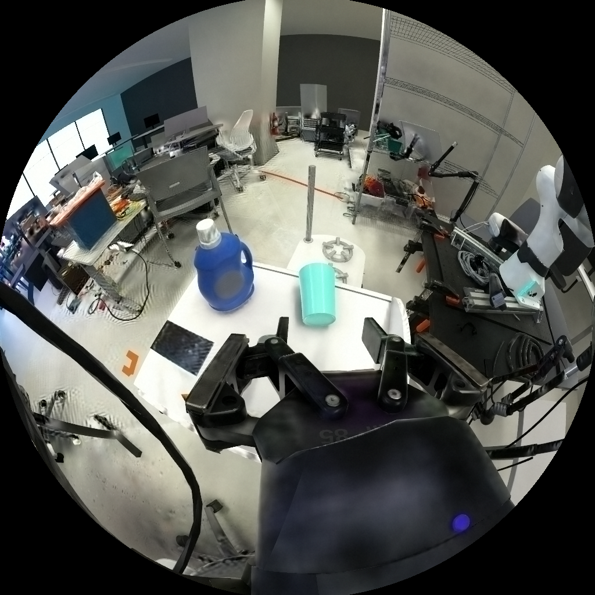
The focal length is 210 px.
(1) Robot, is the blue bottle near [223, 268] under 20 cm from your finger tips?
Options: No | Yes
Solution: Yes
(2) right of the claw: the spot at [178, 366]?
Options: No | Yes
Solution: No
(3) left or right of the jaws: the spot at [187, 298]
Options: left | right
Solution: left
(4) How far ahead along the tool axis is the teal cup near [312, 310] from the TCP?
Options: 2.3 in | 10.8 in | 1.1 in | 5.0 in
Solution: 2.3 in
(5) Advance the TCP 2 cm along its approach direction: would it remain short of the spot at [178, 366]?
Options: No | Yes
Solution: Yes
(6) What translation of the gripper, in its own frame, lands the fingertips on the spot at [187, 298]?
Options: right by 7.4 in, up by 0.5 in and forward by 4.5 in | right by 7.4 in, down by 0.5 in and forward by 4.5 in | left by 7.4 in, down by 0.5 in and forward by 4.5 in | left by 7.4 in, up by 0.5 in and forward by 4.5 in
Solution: left by 7.4 in, down by 0.5 in and forward by 4.5 in
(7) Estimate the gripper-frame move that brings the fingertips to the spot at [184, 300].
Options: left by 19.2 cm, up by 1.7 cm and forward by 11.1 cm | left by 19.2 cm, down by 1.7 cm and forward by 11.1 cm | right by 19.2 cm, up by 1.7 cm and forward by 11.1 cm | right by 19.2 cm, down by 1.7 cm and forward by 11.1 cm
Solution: left by 19.2 cm, down by 1.7 cm and forward by 11.1 cm
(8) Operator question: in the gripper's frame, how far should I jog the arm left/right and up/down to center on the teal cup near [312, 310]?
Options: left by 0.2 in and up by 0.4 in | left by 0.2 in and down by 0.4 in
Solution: left by 0.2 in and down by 0.4 in
